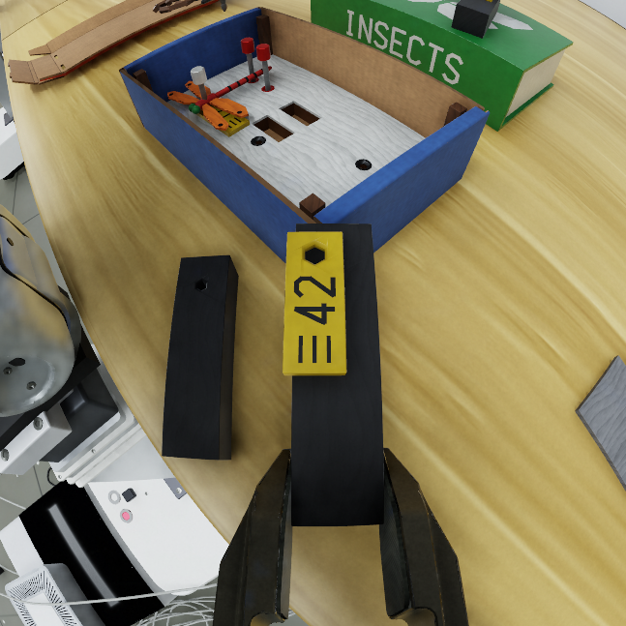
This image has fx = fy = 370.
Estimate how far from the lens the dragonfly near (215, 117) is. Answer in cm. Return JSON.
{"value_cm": 21.2}

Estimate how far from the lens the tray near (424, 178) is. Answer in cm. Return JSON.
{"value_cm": 16.8}

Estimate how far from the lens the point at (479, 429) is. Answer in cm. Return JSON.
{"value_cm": 16.0}

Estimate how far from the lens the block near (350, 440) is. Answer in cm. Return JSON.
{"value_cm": 9.8}

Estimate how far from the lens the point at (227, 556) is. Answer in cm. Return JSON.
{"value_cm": 7.6}

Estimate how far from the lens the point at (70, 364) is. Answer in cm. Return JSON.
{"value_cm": 18.5}

